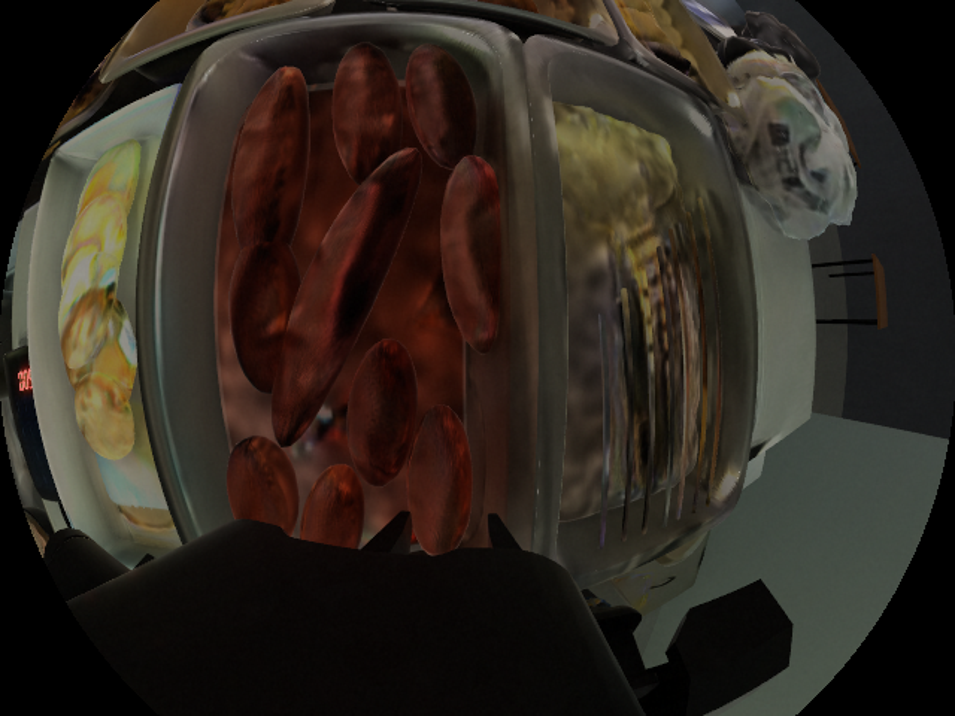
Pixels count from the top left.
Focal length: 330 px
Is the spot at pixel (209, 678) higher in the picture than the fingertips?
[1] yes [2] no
[2] no
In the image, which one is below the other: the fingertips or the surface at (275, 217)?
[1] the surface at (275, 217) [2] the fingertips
[2] the fingertips
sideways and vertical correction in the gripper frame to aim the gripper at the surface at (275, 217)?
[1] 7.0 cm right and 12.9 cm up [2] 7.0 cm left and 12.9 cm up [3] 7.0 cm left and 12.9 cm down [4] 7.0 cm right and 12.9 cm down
[2] 7.0 cm left and 12.9 cm up
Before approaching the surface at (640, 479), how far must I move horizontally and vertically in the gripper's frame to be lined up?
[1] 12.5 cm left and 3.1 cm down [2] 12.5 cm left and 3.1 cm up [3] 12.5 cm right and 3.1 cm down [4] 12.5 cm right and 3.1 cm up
[3] 12.5 cm right and 3.1 cm down
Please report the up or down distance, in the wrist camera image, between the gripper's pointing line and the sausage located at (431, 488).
1.1 cm up
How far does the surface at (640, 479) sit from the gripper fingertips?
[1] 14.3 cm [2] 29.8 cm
[1] 14.3 cm
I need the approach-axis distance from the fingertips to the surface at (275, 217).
1.4 cm
